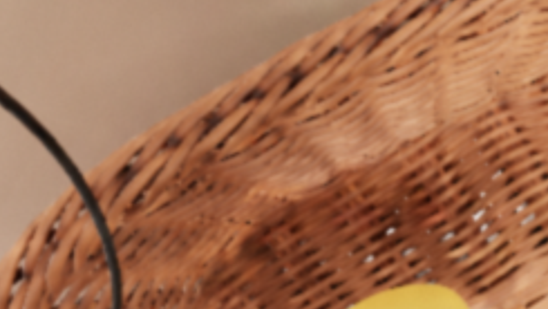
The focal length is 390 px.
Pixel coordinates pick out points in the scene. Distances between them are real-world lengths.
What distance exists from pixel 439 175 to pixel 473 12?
0.076 m

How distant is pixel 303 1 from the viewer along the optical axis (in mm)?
198

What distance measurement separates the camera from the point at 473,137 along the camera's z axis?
14.3 cm

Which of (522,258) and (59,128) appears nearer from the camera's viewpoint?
(522,258)

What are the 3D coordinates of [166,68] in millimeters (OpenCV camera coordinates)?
(-49, -45, 222)

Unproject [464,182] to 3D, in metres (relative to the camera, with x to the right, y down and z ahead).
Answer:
(0.076, 0.011, 0.142)

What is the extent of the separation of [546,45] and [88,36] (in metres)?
0.215

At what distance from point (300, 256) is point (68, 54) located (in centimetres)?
15.9

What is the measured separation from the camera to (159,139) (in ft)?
0.374

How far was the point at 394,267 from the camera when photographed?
0.152 m

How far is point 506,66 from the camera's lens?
0.393ft

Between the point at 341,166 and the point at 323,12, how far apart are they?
0.088 metres

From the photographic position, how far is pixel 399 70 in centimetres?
10.3

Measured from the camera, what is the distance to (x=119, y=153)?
0.120 meters

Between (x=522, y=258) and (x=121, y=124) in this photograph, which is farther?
(x=121, y=124)

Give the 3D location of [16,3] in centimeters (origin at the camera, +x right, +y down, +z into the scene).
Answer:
(-11.9, -7.7, 23.9)

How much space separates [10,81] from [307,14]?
0.154 metres

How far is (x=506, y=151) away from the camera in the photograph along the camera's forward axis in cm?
13.9

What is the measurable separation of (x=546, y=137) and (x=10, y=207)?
26.7cm

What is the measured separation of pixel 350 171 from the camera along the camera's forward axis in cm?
15.8
